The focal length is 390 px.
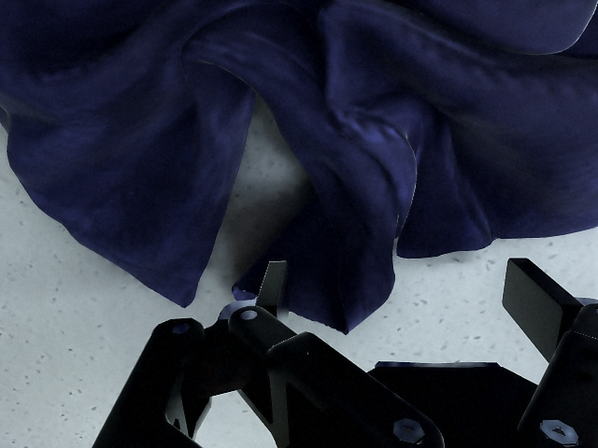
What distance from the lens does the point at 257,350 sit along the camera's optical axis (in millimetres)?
99

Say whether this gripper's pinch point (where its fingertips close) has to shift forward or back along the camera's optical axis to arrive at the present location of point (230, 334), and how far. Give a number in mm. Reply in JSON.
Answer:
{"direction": "back", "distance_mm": 55}

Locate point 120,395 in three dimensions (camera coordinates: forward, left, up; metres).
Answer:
(0.085, 0.039, -0.037)

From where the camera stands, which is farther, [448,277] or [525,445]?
[448,277]

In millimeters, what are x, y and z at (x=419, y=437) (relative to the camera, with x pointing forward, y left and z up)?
(67, -21, -37)

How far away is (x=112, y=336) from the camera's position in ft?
0.663

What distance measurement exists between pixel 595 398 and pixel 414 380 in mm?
33

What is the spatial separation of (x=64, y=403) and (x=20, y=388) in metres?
0.025

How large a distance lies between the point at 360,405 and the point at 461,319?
0.132m

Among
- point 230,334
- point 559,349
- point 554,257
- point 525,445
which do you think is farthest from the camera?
point 554,257

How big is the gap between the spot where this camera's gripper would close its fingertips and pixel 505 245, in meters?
0.055

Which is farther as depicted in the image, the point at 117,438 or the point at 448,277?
the point at 448,277

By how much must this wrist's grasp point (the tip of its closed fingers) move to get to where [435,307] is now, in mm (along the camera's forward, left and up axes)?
(19, -27, -21)

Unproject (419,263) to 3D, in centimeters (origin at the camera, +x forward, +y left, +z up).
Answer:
(17.9, -5.5, -1.8)

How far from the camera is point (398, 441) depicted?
0.218 feet

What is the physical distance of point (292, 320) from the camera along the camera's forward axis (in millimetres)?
193

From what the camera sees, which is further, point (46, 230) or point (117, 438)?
point (46, 230)

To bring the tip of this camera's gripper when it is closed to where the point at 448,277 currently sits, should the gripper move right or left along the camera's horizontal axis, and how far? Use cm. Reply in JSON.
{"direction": "right", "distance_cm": 3.1}

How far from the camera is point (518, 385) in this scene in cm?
8.6

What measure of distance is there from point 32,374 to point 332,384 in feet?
0.687

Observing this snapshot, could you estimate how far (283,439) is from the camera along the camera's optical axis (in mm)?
98

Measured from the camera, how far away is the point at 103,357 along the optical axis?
0.207 m

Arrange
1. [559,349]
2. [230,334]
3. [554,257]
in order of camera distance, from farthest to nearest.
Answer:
[554,257] > [230,334] > [559,349]

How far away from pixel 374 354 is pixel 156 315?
11.1cm

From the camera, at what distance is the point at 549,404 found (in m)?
0.072

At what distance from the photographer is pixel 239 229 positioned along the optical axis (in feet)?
0.585

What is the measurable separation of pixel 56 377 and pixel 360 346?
16.6 centimetres
